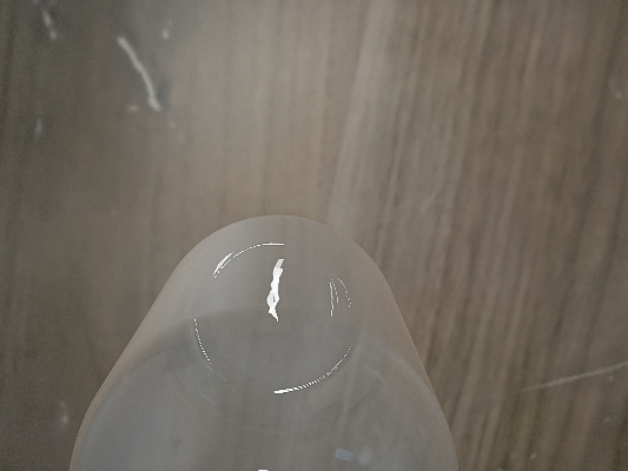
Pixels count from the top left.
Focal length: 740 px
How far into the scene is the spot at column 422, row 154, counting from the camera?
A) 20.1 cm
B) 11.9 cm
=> A)
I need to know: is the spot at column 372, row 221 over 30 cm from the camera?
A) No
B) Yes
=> A)
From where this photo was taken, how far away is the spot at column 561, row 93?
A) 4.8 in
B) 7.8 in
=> B)
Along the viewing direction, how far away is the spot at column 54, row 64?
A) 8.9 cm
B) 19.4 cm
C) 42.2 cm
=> B)
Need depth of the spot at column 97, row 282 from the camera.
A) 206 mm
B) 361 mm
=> A)
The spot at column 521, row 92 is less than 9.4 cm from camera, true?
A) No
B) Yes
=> A)
